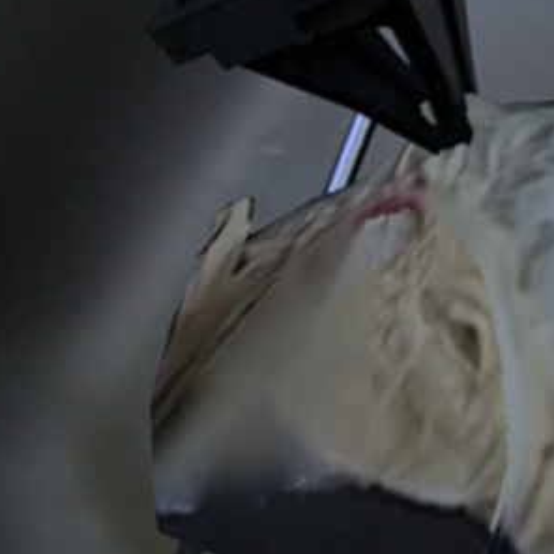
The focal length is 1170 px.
is the spot at pixel (487, 412) nearer to camera compared to the spot at pixel (517, 29)
Return a boolean.
True
Is the spot at pixel (25, 364) more remote from the camera than the spot at pixel (365, 291)? Return a boolean.
True
When you look at this picture and think about how far things are from the camera, which would you say is nearer, the spot at pixel (87, 377) or the spot at pixel (379, 42)?
The spot at pixel (379, 42).
How much is the distance from the spot at pixel (365, 291) to the spot at pixel (517, 29)?
135 millimetres.
Need depth of the spot at pixel (30, 0) from the camera.
449 millimetres.
How far do you reckon the spot at pixel (487, 412) is from the spot at pixel (30, 0)?
242 millimetres.
